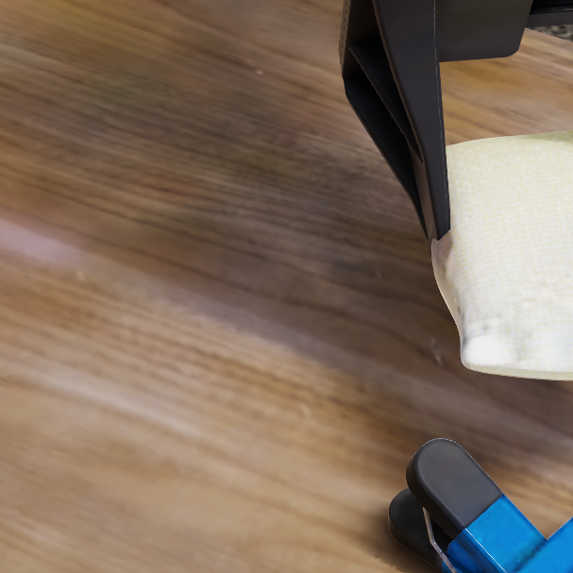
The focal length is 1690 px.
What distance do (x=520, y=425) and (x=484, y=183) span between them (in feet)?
0.270

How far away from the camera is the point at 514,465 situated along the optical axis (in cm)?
54.4

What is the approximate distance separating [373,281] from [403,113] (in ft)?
0.295

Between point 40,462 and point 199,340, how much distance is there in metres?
0.075

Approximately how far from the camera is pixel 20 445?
1.805ft

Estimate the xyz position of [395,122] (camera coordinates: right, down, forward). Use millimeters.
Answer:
(36, -54, 560)

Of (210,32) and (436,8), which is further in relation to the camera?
(210,32)

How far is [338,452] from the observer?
1.799 ft

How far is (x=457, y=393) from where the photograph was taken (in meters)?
0.568

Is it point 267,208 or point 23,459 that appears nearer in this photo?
point 23,459

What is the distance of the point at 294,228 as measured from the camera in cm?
63.1

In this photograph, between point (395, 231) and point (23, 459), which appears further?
point (395, 231)

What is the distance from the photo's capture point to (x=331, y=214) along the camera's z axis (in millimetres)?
637

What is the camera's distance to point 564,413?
22.10 inches

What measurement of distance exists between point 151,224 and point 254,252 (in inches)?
1.64

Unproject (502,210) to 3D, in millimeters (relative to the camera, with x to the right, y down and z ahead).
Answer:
(68, -24, 529)

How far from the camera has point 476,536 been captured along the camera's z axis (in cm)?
49.3
